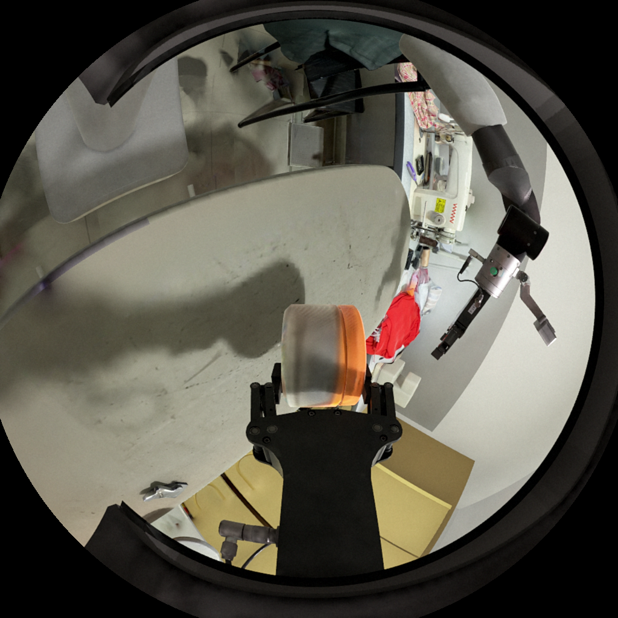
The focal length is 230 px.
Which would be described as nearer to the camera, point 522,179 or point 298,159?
point 522,179

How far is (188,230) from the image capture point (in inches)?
5.42

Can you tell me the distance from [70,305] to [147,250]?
6.8 cm

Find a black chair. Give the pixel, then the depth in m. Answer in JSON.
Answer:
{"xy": [331, 69], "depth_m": 0.427}

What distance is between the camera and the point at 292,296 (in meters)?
0.249

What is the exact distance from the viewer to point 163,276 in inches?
5.35

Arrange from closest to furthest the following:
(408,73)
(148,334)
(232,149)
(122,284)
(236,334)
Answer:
(122,284) → (148,334) → (236,334) → (408,73) → (232,149)

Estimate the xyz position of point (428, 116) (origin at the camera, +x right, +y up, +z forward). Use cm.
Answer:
(46.4, 74.6, 55.8)

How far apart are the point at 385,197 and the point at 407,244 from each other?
7.30 inches

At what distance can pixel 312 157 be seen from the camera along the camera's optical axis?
109.2 cm

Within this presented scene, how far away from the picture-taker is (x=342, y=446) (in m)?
0.104

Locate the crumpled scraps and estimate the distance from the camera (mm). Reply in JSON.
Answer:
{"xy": [262, 71], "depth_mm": 675}

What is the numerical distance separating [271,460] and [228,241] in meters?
0.157

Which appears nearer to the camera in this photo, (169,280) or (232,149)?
(169,280)

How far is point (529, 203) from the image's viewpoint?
0.218 m

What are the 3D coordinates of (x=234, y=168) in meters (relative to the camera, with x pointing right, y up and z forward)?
(-0.355, 0.669, 0.893)

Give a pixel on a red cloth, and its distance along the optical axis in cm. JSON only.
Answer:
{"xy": [395, 333], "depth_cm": 92.6}

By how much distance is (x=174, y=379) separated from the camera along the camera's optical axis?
171 mm

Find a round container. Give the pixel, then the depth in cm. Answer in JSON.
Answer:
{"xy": [303, 371], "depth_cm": 15.2}

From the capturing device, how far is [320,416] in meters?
0.123

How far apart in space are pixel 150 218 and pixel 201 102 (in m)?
1.036
